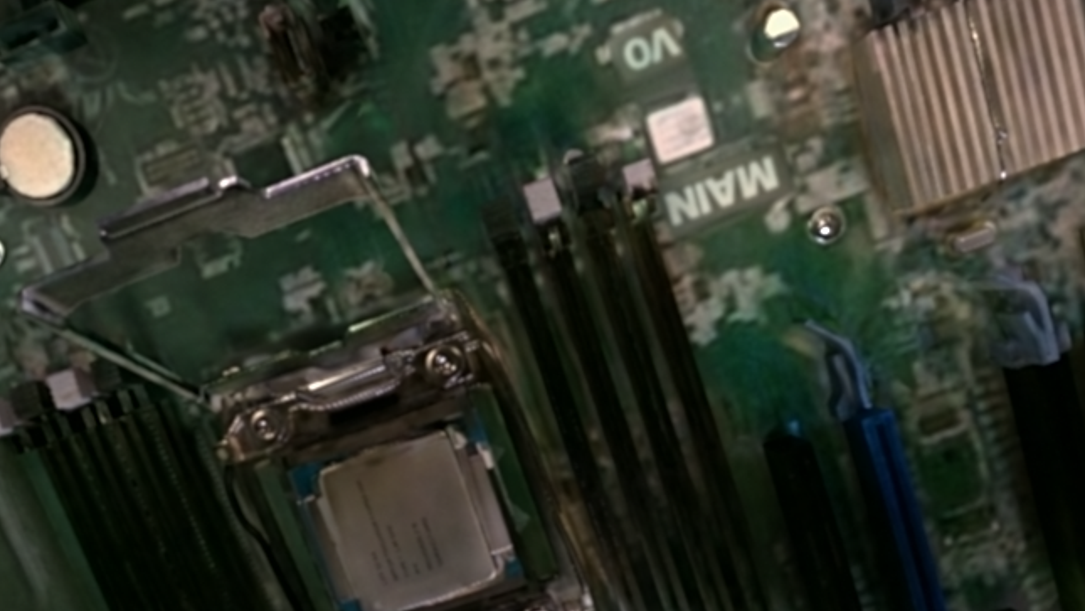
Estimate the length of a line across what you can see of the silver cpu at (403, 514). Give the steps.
Physical size ~ 4.4 cm
Edges: (379, 439), (433, 602)
Size in pixels = sqrt((433 - 379)**2 + (602 - 439)**2) = 172 px
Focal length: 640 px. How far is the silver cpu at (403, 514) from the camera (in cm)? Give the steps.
Distance from the camera = focal length * physical size / size in pixels = 640 * 4.4 / 172 = 16.4 cm
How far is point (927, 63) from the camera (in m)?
0.139
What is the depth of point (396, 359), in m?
0.159
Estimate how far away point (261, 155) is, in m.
0.154
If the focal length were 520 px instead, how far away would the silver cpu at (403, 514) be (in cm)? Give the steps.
Distance from the camera = focal length * physical size / size in pixels = 520 * 4.4 / 172 = 13.3 cm
